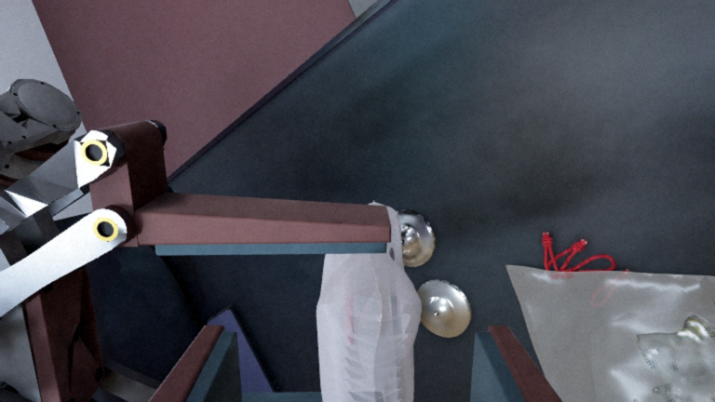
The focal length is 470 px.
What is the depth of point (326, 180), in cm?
46.8
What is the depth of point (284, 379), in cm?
57.5
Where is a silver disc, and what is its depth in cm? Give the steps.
Pixel: (453, 303)
Edge pixels: (440, 281), (447, 337)
Size in the image = √((447 − 440)² + (337 − 281)²) = 56 px
Real size ≈ 5.3 cm
Distance = focal length × real size / size in the image = 470 × 5.3 / 56 = 44.5 cm
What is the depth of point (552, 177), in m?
0.343
